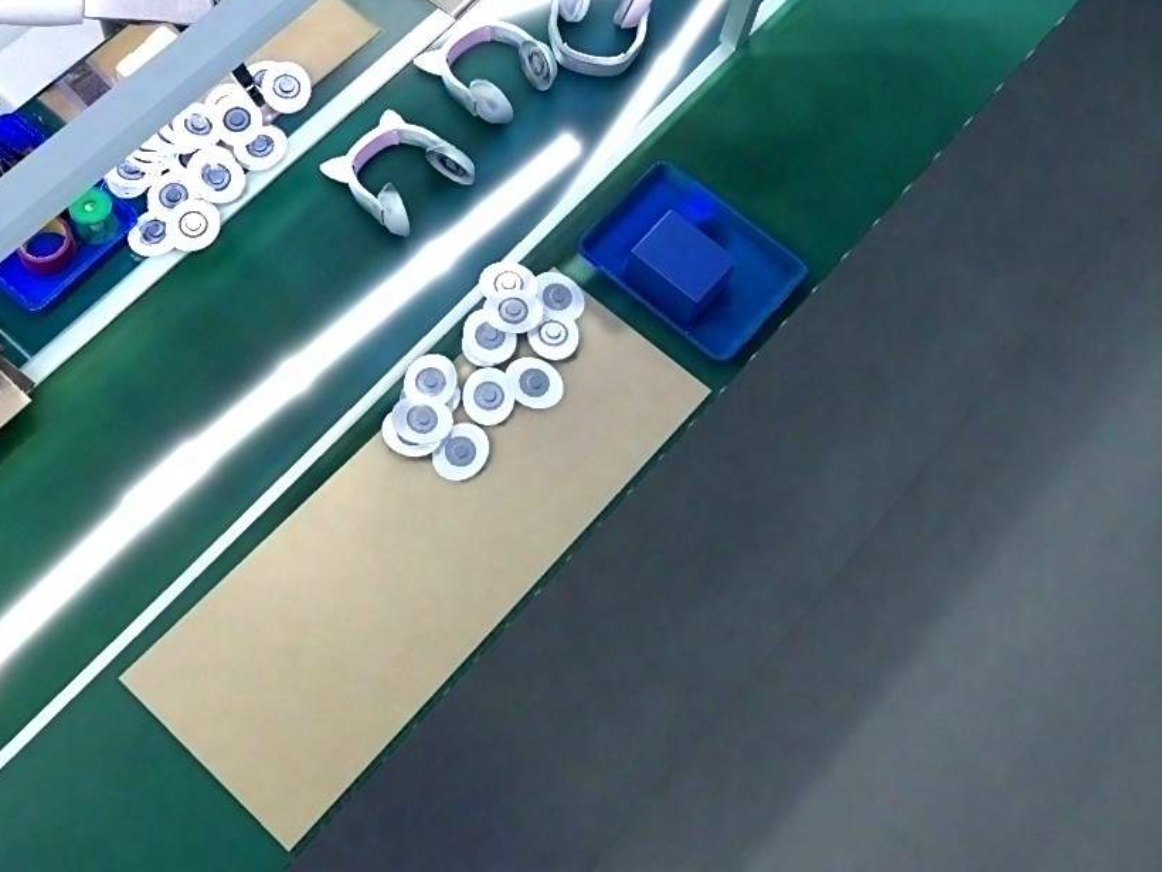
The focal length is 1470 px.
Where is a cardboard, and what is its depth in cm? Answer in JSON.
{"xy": [291, 713], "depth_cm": 214.2}
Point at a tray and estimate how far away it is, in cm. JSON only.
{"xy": [687, 282], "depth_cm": 236.9}
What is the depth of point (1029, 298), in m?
3.284
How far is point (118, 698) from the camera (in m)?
2.148
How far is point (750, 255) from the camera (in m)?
2.494
